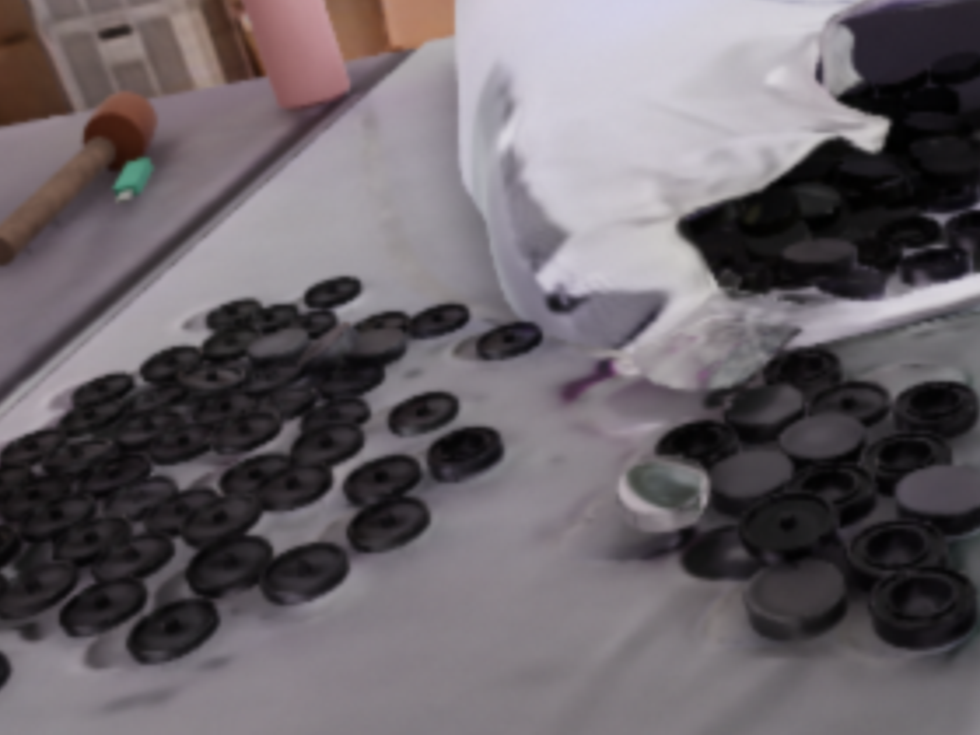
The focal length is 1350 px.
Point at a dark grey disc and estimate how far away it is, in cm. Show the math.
Position in the image: (775, 610)
Edge pixels: (745, 611), (846, 590)
Size in the image = √((846 − 745)² + (611 − 590)²) = 103 px
Real size ≈ 3.3 cm
Depth = focal length × real size / size in the image = 1350 × 3.3 / 103 = 43.3 cm
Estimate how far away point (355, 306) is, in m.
0.79
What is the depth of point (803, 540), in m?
0.46
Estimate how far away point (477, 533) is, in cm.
53.1
